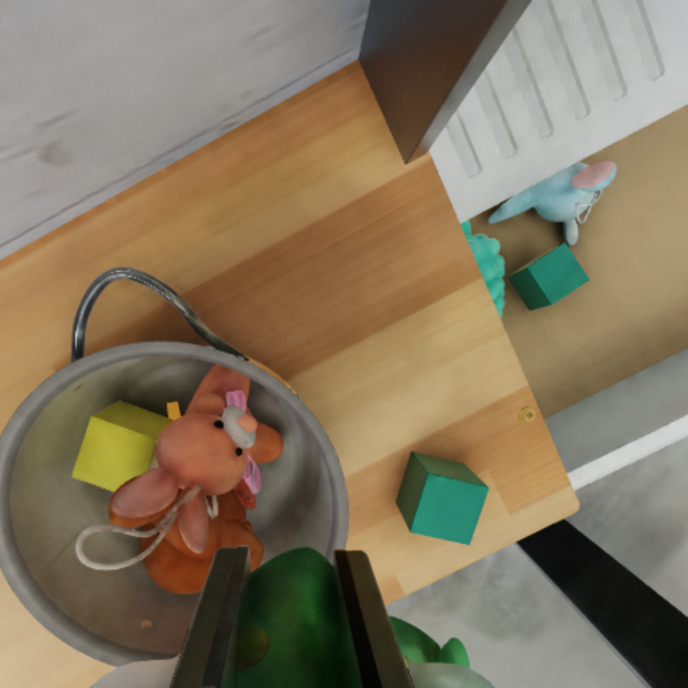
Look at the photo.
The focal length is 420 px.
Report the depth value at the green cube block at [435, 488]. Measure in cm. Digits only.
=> 18.8
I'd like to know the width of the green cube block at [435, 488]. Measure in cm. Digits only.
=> 4.0
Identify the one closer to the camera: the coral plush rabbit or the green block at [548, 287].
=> coral plush rabbit
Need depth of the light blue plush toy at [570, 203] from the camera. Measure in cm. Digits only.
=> 27.3
